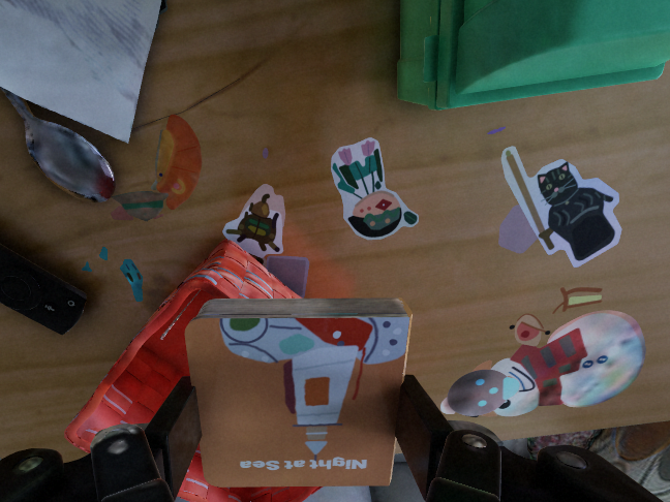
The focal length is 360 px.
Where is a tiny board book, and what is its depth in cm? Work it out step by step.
Location: (301, 397)
Edges: (196, 393), (399, 391)
Span in the image = √((399 − 196)² + (393 − 391)²) = 203 px
Actual span ≈ 6.8 cm
Distance from the camera = focal length × actual span / span in the image = 360 × 6.8 / 203 = 12.1 cm
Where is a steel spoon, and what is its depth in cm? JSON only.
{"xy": [83, 174], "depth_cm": 19.9}
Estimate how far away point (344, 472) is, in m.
0.135
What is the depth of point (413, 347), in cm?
27.0
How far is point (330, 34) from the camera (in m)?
0.179
